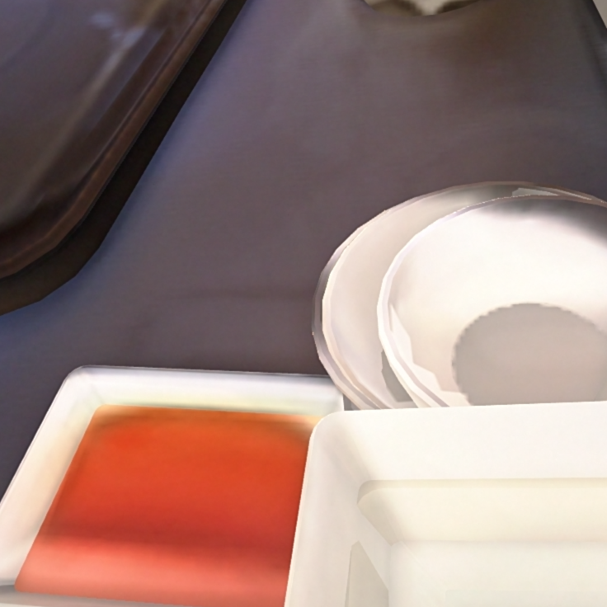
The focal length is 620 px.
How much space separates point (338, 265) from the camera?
0.454 feet

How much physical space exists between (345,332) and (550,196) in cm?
5.4

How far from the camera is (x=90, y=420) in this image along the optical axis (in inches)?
6.53

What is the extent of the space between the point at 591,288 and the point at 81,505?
13.0 centimetres

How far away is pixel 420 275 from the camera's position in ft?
0.438

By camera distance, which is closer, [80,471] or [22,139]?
[80,471]

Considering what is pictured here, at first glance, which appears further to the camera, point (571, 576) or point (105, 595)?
point (105, 595)

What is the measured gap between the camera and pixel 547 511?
9.0 centimetres

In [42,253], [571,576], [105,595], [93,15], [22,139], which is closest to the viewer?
[571,576]

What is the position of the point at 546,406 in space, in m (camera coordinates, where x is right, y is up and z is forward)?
(0.034, -0.014, 0.084)

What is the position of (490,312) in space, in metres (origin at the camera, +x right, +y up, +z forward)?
(0.043, -0.002, 0.140)

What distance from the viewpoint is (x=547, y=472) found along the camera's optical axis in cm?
8.9

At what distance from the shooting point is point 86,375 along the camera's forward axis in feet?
0.545

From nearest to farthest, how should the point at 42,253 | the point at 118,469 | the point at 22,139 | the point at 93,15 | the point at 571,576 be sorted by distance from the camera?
1. the point at 571,576
2. the point at 118,469
3. the point at 42,253
4. the point at 22,139
5. the point at 93,15

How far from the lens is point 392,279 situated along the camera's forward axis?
4.92 inches

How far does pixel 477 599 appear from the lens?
9.0cm

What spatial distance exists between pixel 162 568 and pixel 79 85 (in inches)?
10.72

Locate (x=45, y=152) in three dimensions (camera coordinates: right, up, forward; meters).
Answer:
(-0.118, 0.069, 0.292)

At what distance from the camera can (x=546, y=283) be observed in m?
0.139

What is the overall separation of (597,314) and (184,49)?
0.800 ft

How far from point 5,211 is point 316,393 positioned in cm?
18.4
